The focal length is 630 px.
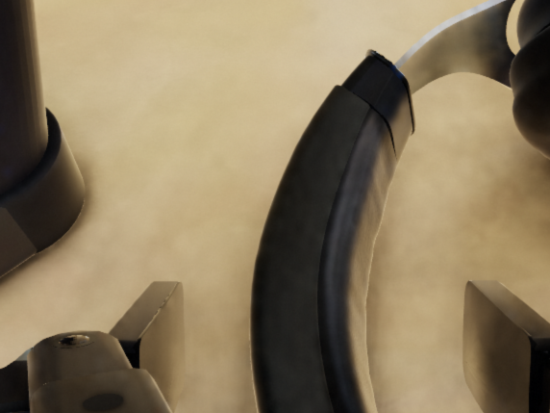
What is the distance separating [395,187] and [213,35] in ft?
0.34

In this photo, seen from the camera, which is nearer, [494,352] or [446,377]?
[494,352]

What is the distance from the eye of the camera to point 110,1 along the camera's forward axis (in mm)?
272

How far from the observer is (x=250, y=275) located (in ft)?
0.63

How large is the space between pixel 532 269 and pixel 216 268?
0.10 meters

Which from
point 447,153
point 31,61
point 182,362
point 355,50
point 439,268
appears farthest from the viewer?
point 355,50

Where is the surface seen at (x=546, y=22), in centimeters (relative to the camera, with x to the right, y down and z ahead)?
(7.2, -4.8, 16.5)

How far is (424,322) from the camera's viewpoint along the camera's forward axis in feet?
0.60

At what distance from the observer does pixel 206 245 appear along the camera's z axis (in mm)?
199

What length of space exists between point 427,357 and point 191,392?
2.57 inches

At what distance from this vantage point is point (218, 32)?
259 mm

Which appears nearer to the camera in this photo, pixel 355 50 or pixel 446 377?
pixel 446 377

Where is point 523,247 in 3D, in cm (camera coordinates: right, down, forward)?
(7.8, 1.3, 19.6)

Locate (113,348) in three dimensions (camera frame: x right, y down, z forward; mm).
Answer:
(-21, 18, 84)

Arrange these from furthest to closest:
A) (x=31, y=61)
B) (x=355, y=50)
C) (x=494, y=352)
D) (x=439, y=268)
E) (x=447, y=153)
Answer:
(x=355, y=50) → (x=447, y=153) → (x=439, y=268) → (x=31, y=61) → (x=494, y=352)

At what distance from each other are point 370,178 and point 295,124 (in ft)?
0.24

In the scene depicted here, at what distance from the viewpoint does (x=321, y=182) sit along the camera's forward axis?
15.3 cm

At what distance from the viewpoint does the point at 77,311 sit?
0.611 ft

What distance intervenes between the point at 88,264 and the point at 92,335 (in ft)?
0.37

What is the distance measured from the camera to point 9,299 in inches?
7.43

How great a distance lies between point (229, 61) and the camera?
0.25 meters

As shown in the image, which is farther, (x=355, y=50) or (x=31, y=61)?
(x=355, y=50)

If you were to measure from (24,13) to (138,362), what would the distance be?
3.82 inches
